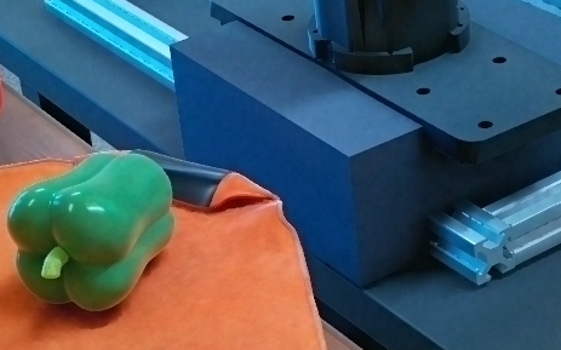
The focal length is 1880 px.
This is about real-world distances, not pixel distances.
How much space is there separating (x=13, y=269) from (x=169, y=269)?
2.23 inches

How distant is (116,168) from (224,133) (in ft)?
0.584

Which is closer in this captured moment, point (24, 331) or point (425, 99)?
point (24, 331)

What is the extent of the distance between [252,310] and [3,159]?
16.1 centimetres

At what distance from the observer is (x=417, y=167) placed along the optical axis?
0.757m

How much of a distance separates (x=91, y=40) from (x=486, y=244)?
322 millimetres

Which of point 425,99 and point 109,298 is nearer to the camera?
point 109,298

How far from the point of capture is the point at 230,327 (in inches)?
24.74

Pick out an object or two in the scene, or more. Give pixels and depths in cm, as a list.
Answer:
- green bell pepper (76,247): 62.1 cm

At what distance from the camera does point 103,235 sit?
2.028ft

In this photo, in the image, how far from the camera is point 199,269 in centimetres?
66.0

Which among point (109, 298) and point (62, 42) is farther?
point (62, 42)

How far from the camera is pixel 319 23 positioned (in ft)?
2.632

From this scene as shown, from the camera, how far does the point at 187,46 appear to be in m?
0.836

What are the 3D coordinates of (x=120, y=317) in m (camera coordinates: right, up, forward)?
(-0.054, -0.049, 0.639)

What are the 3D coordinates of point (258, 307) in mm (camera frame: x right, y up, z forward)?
(-7, -45, 637)

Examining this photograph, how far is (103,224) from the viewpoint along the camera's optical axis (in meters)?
0.618

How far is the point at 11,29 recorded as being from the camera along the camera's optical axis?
102.4 cm
